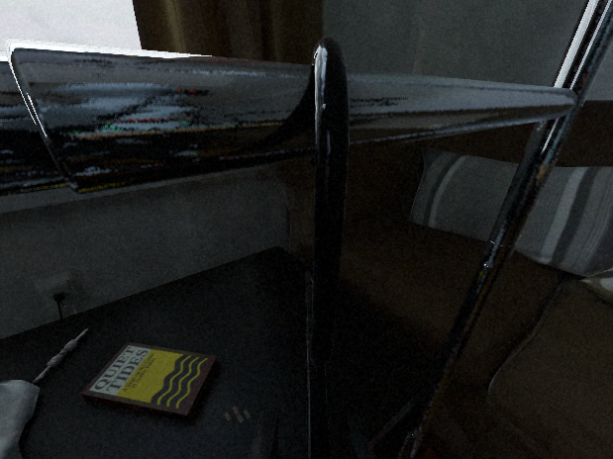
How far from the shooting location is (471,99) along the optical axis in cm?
9.9

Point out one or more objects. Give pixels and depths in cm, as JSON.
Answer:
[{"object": "black hanger", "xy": [336, 94], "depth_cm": 5.1}, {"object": "clothes rack", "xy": [221, 103], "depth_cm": 4.4}, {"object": "yellow book", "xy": [157, 390], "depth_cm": 37.7}]

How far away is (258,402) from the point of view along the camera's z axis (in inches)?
15.08

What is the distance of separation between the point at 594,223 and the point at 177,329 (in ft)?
3.51

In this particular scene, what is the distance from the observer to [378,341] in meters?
0.50

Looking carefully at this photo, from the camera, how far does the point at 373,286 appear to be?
27.38 inches

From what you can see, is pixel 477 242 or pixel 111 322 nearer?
pixel 111 322

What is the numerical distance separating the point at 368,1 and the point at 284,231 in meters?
1.12

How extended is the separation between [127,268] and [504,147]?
57.61 inches

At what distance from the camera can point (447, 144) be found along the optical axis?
110.0cm

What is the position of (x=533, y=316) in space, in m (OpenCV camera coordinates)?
(0.516, 0.203, 0.581)

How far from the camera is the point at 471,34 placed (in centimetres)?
135.5

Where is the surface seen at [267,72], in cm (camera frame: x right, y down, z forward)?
(-0.7, -2.9, 5.0)

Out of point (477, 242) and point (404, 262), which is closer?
point (404, 262)

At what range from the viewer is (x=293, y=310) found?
0.57 m

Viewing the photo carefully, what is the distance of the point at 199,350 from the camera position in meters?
0.47

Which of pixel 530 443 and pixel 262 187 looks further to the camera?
pixel 262 187

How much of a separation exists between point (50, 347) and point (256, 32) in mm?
936
